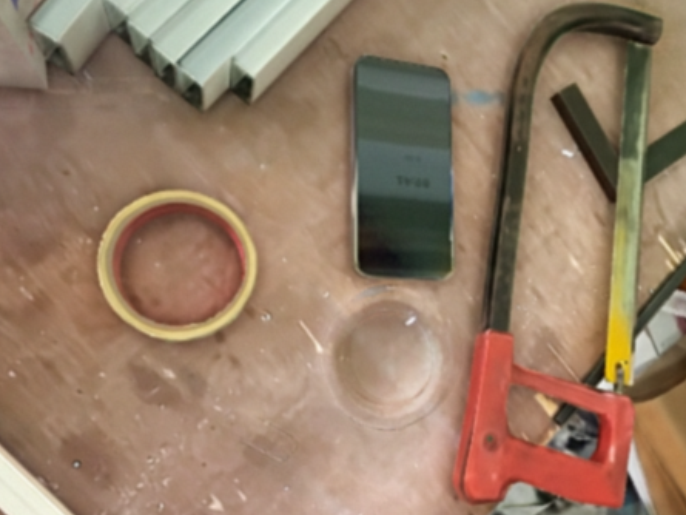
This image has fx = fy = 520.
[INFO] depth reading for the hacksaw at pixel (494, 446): 0.353m
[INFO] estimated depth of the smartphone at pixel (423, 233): 0.386m
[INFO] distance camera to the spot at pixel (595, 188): 0.445m
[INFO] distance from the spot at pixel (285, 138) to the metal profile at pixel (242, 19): 0.078m
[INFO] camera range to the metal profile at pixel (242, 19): 0.353m
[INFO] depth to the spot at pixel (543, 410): 0.393m
